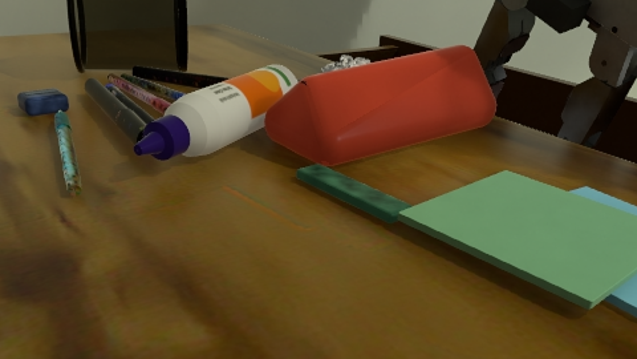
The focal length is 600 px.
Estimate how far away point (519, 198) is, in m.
0.308
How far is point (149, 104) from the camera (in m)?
0.447
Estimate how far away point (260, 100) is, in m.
0.383
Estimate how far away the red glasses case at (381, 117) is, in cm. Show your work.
Physical size ≈ 5.8 cm
Edges: (367, 63), (390, 151)
Size in the image = √((390 − 367)² + (151 − 63)²) = 91 px
Distance from the camera = focal length × physical size ÷ size in the image = 600 × 5.8 ÷ 91 = 38.2 cm
